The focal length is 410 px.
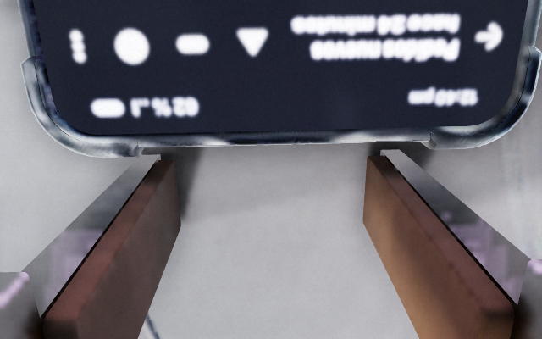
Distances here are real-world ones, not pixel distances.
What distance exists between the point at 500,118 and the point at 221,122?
0.045 meters

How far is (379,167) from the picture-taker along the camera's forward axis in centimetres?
7.5

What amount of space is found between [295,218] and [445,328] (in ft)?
0.144

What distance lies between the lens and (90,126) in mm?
66

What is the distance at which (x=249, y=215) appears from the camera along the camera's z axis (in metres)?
0.087

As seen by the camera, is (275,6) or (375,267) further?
(375,267)

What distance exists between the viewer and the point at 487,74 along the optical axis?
0.211ft

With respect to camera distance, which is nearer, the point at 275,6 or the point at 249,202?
the point at 275,6

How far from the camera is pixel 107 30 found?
0.200 ft

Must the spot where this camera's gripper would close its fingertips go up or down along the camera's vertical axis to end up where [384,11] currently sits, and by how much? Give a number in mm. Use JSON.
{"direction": "up", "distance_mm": 28}

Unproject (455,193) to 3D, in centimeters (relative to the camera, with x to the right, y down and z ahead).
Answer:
(3.9, 0.5, 8.6)

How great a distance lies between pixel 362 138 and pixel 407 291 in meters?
0.024

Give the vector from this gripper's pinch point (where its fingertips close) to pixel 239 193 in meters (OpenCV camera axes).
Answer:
(-0.007, 0.001, 0.001)

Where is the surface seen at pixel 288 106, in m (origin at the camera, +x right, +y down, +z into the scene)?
(0.003, -0.010, 0.065)

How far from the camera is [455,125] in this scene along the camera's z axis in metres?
0.067

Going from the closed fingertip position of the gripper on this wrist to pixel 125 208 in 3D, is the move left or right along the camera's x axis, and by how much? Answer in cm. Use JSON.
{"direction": "left", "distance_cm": 2.1}

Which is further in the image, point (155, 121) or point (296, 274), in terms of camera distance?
point (296, 274)

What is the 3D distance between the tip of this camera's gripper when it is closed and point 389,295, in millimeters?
38

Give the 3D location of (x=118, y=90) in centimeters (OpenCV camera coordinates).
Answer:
(-2.4, -1.2, 6.4)

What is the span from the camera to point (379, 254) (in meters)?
0.074

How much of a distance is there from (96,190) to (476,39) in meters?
0.074

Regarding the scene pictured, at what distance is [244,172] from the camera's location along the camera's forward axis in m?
0.084

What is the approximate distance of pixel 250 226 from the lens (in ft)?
0.289

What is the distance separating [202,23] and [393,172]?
4.0 centimetres
